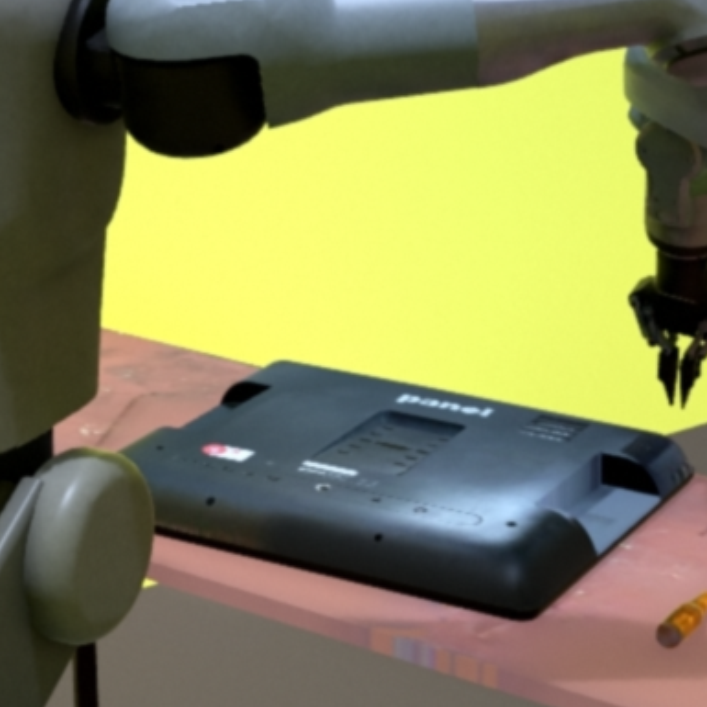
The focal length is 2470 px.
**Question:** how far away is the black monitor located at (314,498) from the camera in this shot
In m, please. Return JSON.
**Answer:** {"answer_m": 2.10}

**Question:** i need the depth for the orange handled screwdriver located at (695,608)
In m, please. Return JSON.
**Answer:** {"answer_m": 1.95}

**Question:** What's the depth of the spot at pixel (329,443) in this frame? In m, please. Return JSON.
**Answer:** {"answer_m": 2.21}

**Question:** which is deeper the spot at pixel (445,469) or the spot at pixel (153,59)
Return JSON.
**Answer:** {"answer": "spot at pixel (445,469)"}

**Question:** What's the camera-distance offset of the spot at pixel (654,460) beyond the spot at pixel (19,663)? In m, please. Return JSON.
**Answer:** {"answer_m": 0.43}

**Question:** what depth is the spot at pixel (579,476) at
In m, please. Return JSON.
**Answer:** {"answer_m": 2.16}

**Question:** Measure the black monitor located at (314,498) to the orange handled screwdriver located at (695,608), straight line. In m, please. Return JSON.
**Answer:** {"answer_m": 0.34}

